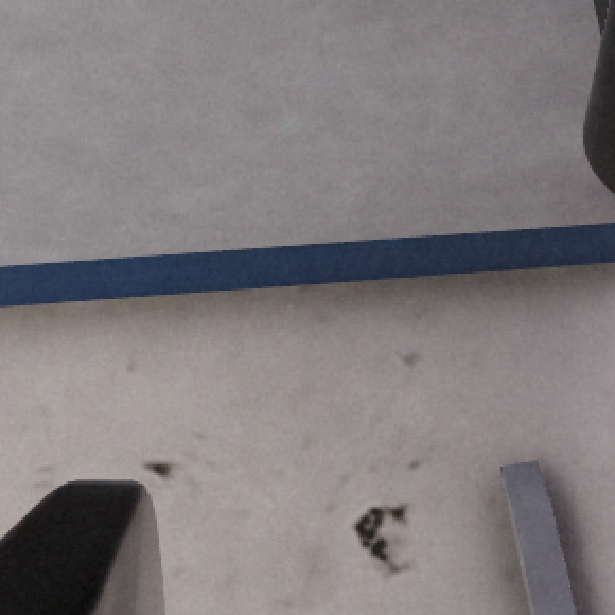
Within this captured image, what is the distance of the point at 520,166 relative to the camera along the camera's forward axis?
188mm

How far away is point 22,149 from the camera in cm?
17.9

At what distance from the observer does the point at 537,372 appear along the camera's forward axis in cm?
23.0

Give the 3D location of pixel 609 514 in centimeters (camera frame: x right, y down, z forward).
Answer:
(4.7, 3.2, 21.9)

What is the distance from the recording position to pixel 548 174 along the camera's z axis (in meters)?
0.190

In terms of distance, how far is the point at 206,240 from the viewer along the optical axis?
20.1 centimetres

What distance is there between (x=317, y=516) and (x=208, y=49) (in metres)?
0.087

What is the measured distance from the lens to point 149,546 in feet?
0.271

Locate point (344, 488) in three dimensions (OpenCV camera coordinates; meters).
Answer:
(0.006, 0.028, 0.223)

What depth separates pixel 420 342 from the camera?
234 mm

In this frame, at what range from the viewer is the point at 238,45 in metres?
0.162

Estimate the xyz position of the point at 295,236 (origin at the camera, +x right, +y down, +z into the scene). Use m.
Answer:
(-0.002, -0.010, 0.202)

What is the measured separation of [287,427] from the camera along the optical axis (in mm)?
228
